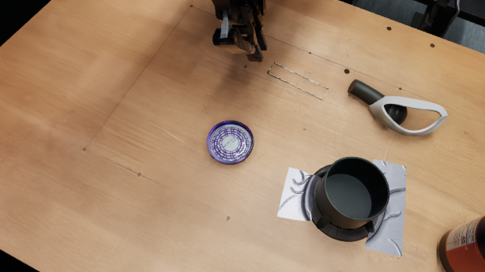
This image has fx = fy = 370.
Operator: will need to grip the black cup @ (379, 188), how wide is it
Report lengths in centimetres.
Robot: 11.0 centimeters
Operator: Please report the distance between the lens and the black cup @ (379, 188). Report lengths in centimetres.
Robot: 47.4 centimeters
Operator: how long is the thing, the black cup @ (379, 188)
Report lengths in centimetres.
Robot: 16.6 centimeters
